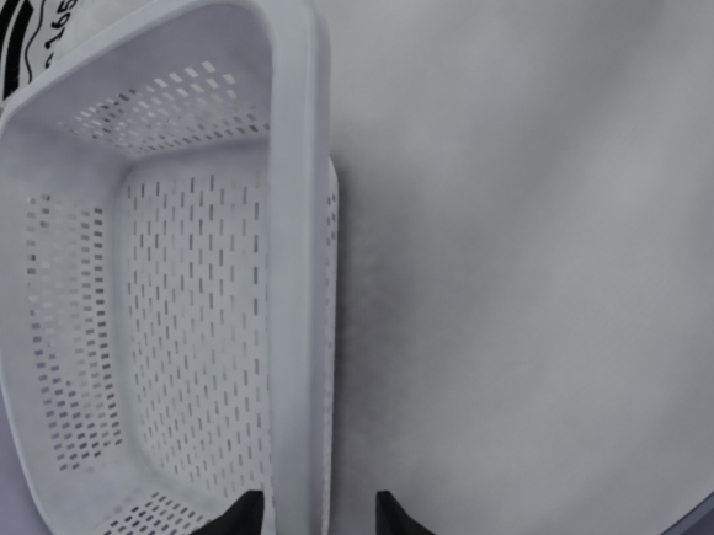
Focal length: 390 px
To face the surface at <512, 508> head-on, the hand should translate 4.4 in to the right and 1.1 in down.
Measured at the fingertips, my distance to the surface at <496, 346> is 4.7 in.
Lining my fingers up with the surface at <376, 65> takes a sideways move of 1.2 in to the right.
The remaining forward travel before the fingers are even with the surface at <376, 65> is 0.9 in.
The surface at <512, 508> appears at a camera distance of 7.0 in.
